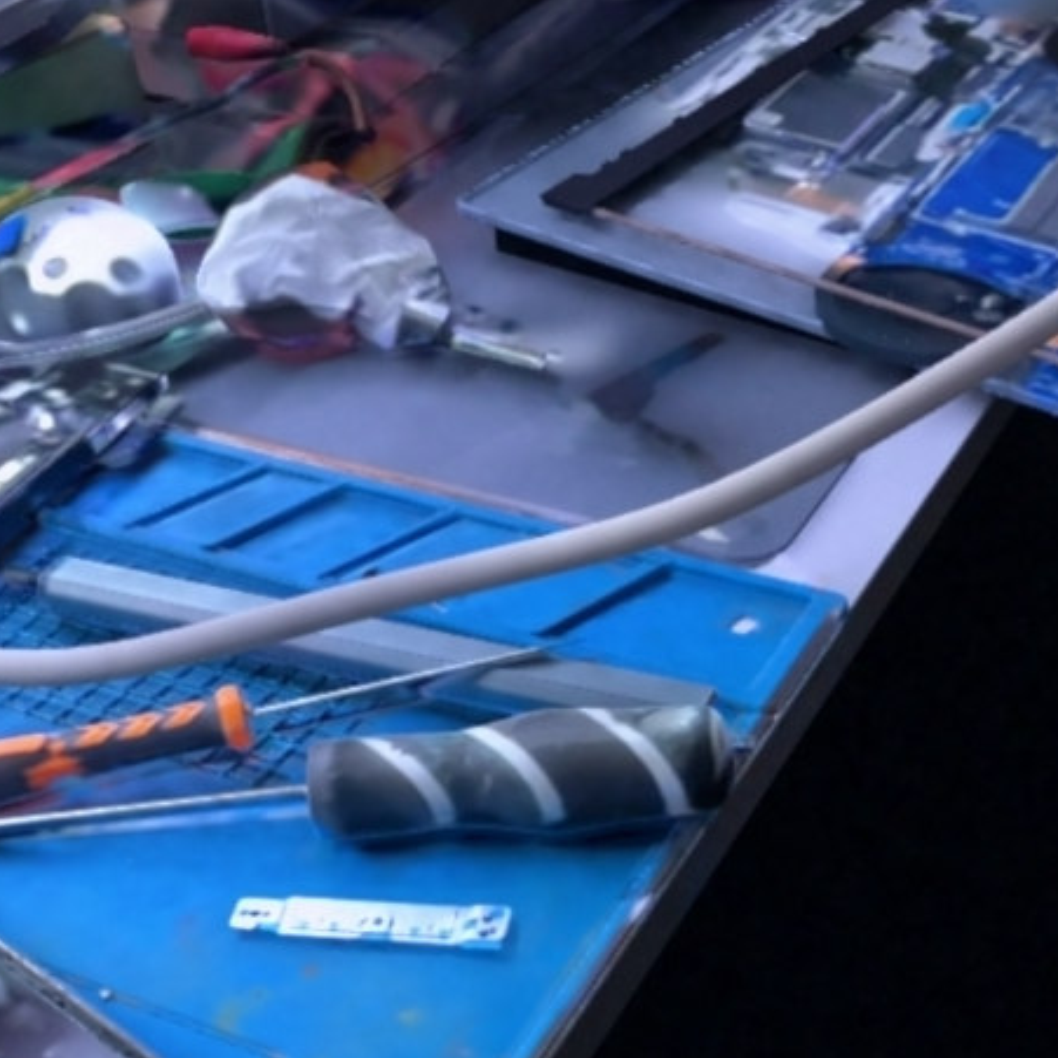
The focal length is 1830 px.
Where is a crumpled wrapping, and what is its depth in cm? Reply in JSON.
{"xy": [303, 235], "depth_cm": 56.8}
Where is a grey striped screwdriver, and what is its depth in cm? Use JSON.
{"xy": [456, 789], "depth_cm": 38.6}
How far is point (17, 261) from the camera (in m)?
0.562
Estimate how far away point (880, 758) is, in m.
1.602
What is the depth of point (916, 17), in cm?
74.2
